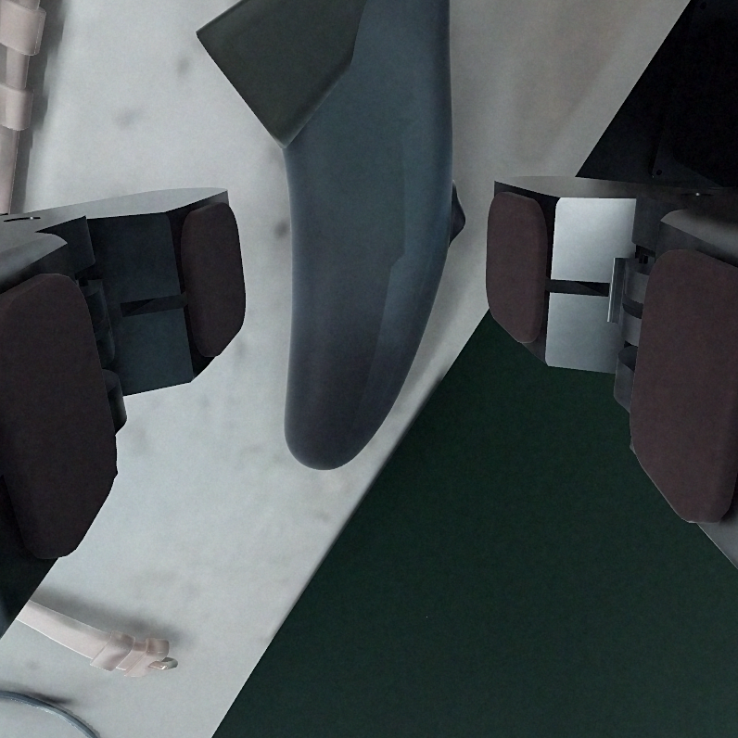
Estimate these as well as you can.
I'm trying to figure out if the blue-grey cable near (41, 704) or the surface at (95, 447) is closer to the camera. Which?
the surface at (95, 447)

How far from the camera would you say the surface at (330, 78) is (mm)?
116 mm

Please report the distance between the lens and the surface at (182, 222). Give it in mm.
110 mm

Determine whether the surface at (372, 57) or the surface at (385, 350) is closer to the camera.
the surface at (372, 57)

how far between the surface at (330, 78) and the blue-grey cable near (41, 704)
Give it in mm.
361 mm

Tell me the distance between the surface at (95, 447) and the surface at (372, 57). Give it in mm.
88 mm

